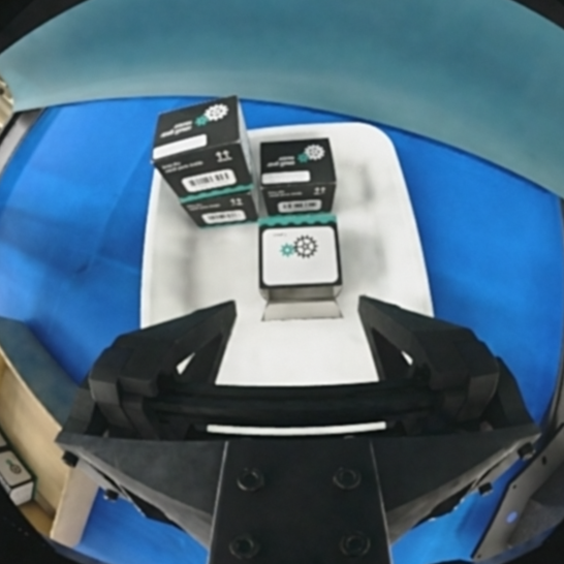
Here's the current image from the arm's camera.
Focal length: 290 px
- the black box seen at (x=287, y=287) distance (gripper tips): 3.6 centimeters.
- forward distance from fingertips along the approach axis to point (x=58, y=263): 10.7 centimeters.
- point (x=182, y=286) L/R of the jaws: Left.
- vertical aim offset for point (x=313, y=169), gripper frame: Up: 6.6 centimeters.
- TCP lateral offset to point (x=313, y=169): Right: 1.3 centimeters.
- point (x=182, y=286) forward offset from fingertips along the approach axis: 7.6 centimeters.
